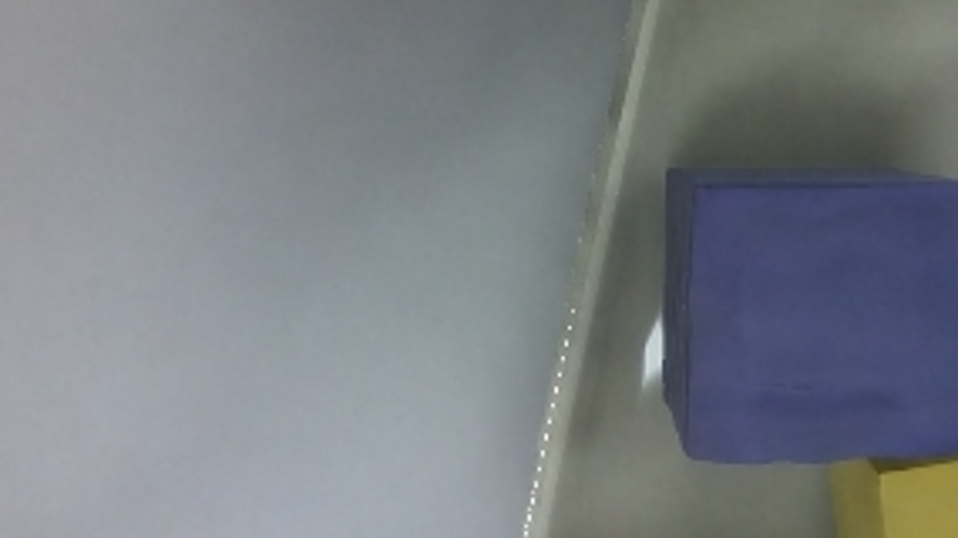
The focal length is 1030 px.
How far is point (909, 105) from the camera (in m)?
0.270
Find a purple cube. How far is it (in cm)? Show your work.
Pixel: (868, 327)
Endpoints: (821, 168), (821, 463)
Size in pixels = 463 − 168 = 295 px
True size ≈ 6.7 cm
Distance from the camera = focal length × true size / size in pixels = 1030 × 6.7 / 295 = 23.4 cm
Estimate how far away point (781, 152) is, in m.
0.272
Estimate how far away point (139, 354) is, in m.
0.281
